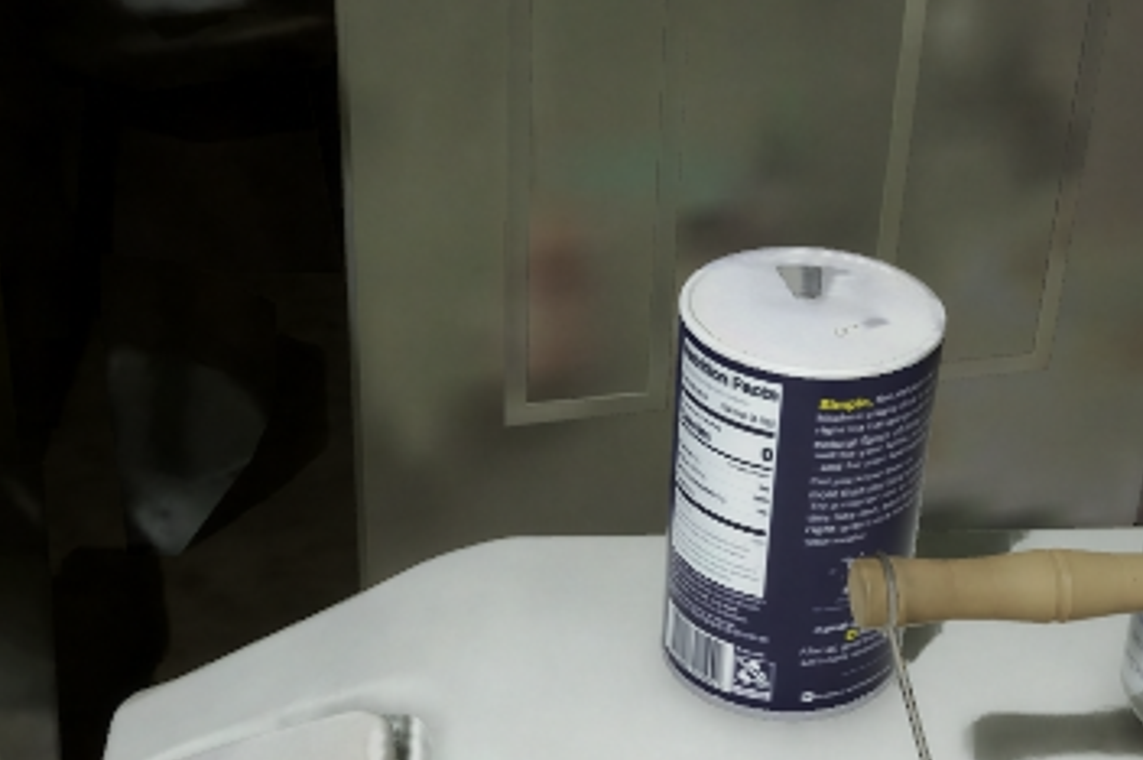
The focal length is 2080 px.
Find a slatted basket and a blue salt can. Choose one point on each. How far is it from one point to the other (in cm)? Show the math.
Slatted basket: pixel (1128, 582), depth: about 56.3 cm
Blue salt can: pixel (780, 443), depth: about 64.6 cm
Gap in the image plane: about 10.5 cm
Depth gap = 64.6 - 56.3 = 8.3 cm
Total distance = sqrt(gap in the image plane^2 + depth gap^2) = sqrt(10.5^2 + 8.3^2) = 13.4 cm
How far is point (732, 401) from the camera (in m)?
0.645
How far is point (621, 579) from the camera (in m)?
0.773
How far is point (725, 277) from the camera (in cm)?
67.9
